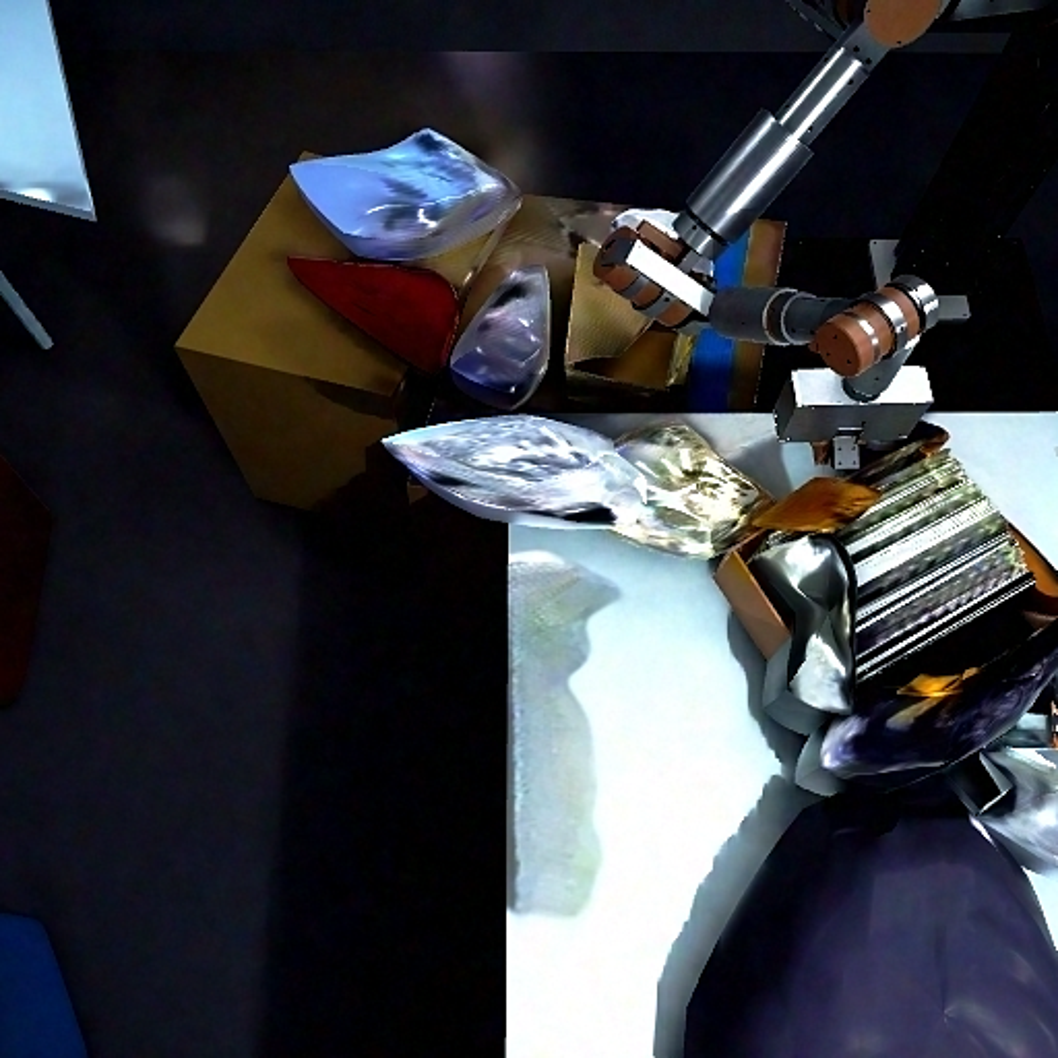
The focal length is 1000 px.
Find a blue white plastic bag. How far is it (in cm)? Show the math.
Location: (416, 174)
Edges: (321, 221), (501, 173)
Size in the image = sqrt((501 - 321)**2 + (221 - 173)**2) = 186 px
Real size ~ 31.0 cm
Depth = focal length * real size / size in the image = 1000 * 31.0 / 186 = 166.7 cm
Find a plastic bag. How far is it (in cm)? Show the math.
Location: (501, 370)
Edges: (475, 314), (549, 351)
Size in the image = sqrt((549 - 475)**2 + (351 - 314)**2) = 83 px
Real size ~ 13.3 cm
Depth = focal length * real size / size in the image = 1000 * 13.3 / 83 = 160.2 cm
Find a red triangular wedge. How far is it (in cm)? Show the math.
Location: (426, 333)
Edges: (353, 328), (398, 264)
Size in the image = sqrt((398 - 353)**2 + (328 - 264)**2) = 78 px
Real size ~ 13.2 cm
Depth = focal length * real size / size in the image = 1000 * 13.2 / 78 = 169.2 cm
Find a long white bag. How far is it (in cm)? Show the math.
Location: (536, 490)
Edges: (395, 457), (646, 482)
Size in the image = sqrt((646 - 395)**2 + (482 - 457)**2) = 252 px
Real size ~ 31.6 cm
Depth = focal length * real size / size in the image = 1000 * 31.6 / 252 = 125.4 cm
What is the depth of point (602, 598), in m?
1.295
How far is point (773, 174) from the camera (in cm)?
104.8
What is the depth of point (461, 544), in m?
1.780
